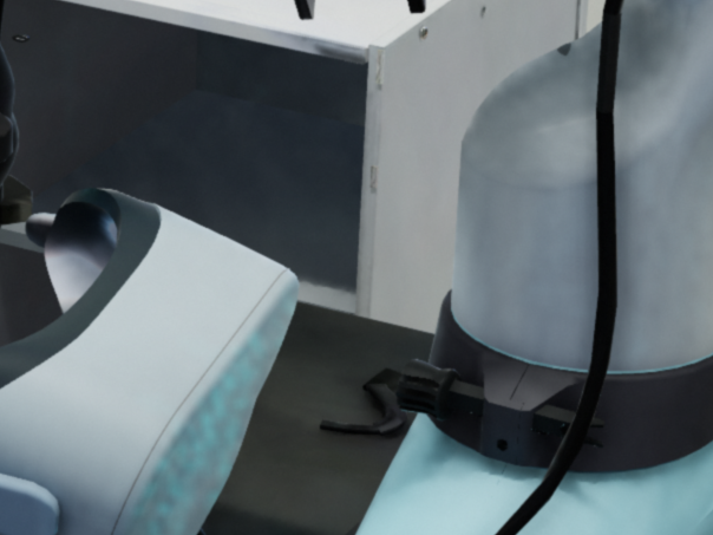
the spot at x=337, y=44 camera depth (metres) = 2.29
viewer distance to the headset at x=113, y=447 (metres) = 1.72
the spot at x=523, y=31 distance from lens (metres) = 2.46
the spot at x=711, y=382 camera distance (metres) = 1.65
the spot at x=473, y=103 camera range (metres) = 2.41
